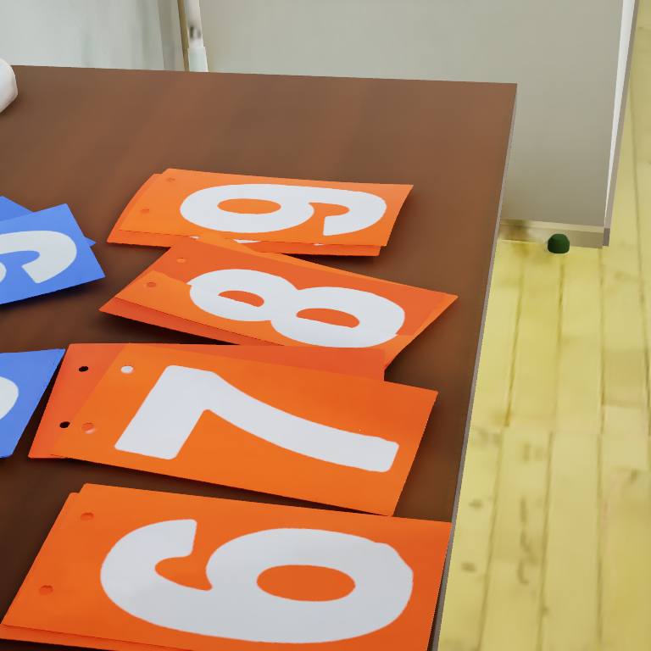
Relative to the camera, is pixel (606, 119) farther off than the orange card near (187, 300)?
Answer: yep
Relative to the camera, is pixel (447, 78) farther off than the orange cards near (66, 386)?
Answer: yep
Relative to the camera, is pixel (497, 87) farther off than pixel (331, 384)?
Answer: yep
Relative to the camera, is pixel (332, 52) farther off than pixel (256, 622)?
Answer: yep
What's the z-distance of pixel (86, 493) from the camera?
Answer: about 20.6 inches
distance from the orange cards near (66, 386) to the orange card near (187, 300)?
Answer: about 3.4 inches
